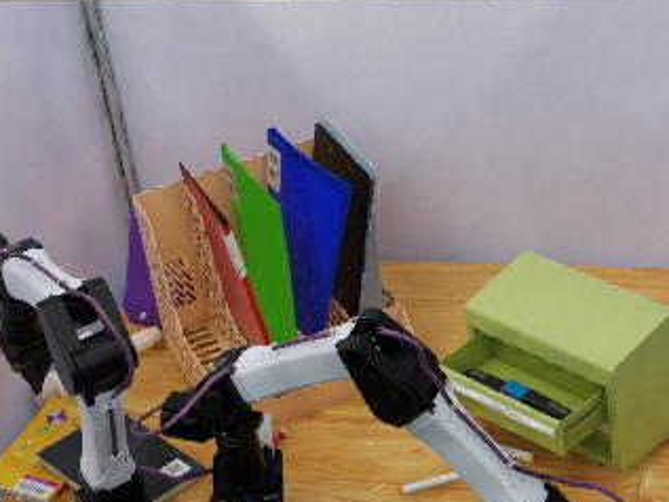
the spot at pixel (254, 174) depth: 2.95 m.
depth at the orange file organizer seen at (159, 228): 2.93 m.
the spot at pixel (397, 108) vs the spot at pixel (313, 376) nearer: The spot at pixel (313, 376).
